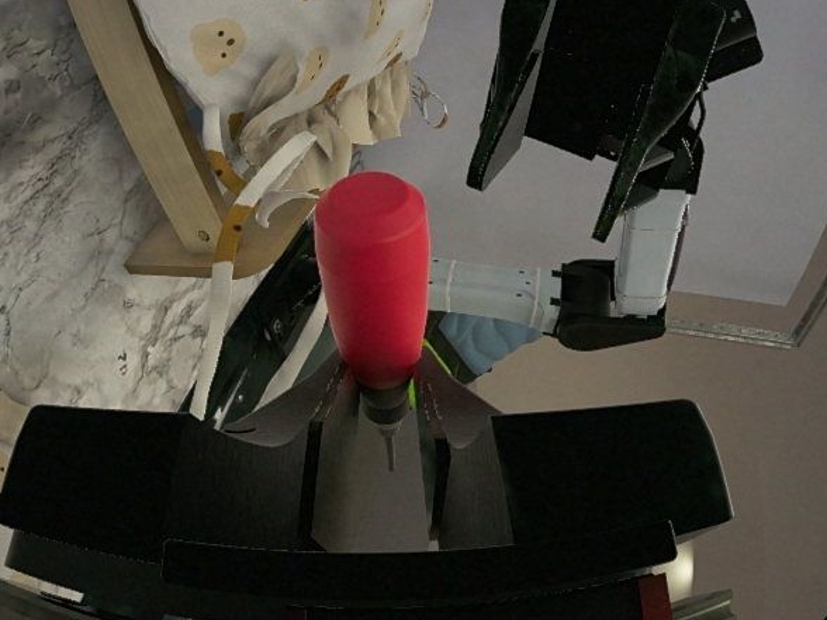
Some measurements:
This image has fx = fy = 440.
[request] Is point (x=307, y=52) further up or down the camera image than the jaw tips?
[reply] up
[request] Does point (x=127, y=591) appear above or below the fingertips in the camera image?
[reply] below
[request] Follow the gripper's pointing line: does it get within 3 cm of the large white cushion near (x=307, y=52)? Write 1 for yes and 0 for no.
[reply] 0
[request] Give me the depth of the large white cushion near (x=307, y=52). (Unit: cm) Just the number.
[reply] 22.9
